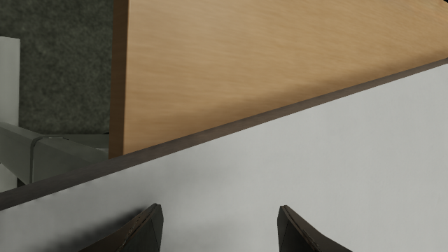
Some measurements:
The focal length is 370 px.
Closer to the jaws, the surface at (432, 120) or is it the surface at (213, 213)?
Answer:
the surface at (213, 213)
fingertips to the surface at (316, 36), forward component along the approach axis only?
Answer:
approximately 14.0 cm
Is the closest approach of the TCP's axis to the surface at (316, 36) within 3.6 cm? (Y/N)
Answer:
N
